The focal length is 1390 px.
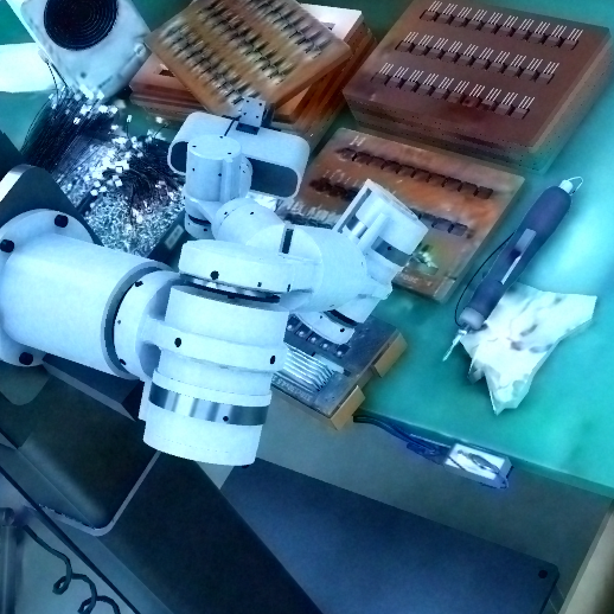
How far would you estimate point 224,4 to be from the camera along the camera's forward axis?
2.023m

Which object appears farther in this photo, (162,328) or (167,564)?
(167,564)

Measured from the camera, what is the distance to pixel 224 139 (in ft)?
5.012

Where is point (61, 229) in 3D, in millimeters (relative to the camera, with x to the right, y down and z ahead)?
(-201, -64, 1140)

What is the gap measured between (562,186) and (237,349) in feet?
2.539

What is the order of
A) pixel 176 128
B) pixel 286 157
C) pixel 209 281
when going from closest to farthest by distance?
pixel 209 281, pixel 286 157, pixel 176 128

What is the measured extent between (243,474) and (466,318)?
730mm

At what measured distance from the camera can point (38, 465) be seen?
1390 mm

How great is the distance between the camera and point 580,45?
172.6 centimetres

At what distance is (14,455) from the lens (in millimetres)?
1399

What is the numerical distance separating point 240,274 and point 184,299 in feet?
0.149

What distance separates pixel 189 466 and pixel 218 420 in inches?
22.78

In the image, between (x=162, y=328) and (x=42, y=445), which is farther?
(x=42, y=445)

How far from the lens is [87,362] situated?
107.0 cm

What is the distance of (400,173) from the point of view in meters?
1.790

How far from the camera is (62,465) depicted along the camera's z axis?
4.618ft

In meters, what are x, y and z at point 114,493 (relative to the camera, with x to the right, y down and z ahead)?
(-0.203, 0.196, 1.480)
